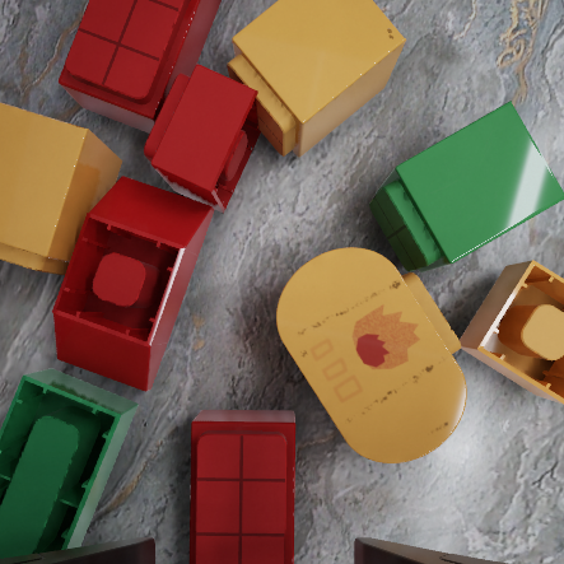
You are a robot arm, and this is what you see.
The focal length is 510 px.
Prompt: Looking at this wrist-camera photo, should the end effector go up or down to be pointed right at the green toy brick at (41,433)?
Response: Needs to go up.

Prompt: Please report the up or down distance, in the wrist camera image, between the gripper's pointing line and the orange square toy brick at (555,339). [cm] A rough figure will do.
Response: About 5 cm up.

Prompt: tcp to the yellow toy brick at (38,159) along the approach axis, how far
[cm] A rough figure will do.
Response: 2 cm in the pointing direction.

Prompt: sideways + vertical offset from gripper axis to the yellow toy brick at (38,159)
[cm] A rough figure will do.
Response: You'd move 6 cm left and 10 cm up.

